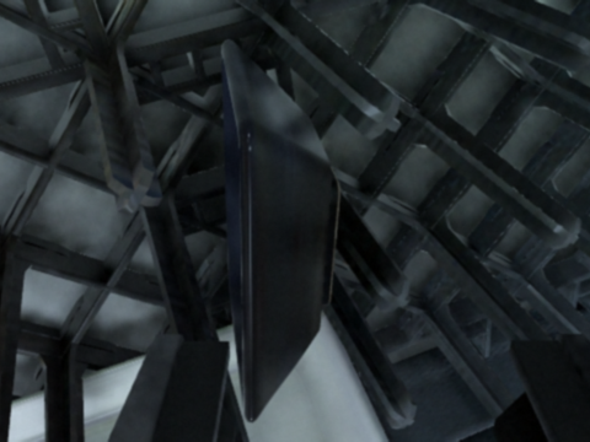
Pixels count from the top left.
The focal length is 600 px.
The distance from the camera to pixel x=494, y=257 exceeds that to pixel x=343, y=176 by 2.0 inches.
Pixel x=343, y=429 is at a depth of 8.6 inches.
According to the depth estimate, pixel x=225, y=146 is 7.6 inches from the camera.
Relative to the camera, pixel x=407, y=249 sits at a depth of 10.2 inches.
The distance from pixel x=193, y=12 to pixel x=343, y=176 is 3.2 inches.
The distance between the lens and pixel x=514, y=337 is 8.1 inches.
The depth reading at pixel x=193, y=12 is 7.7 inches.
